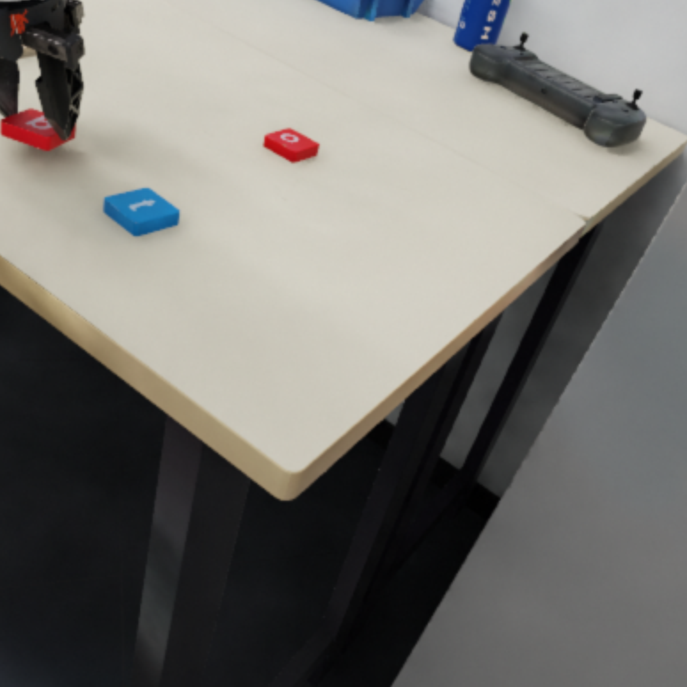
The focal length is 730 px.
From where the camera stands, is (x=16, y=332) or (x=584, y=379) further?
(x=16, y=332)

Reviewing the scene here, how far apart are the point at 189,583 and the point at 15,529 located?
81.1 centimetres

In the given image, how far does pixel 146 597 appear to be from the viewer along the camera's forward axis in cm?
46.3

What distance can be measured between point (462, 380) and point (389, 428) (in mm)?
649

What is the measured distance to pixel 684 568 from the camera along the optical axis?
1.749 feet

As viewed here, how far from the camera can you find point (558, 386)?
1162 millimetres

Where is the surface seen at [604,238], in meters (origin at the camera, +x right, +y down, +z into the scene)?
(0.374, -0.150, 1.018)

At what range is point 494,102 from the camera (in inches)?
31.36

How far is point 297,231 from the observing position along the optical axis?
1.562 feet

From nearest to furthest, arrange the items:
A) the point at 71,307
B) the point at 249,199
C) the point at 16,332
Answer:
the point at 71,307 < the point at 249,199 < the point at 16,332

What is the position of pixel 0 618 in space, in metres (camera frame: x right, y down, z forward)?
(-0.455, 0.366, 1.038)

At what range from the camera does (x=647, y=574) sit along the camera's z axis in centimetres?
55.4

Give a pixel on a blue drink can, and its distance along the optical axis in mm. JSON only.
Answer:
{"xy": [481, 4], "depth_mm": 896}

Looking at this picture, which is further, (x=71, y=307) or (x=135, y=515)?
(x=135, y=515)

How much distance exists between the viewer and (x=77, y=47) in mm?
389

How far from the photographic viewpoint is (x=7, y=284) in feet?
1.291

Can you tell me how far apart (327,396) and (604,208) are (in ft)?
1.299

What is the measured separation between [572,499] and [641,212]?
0.558 meters
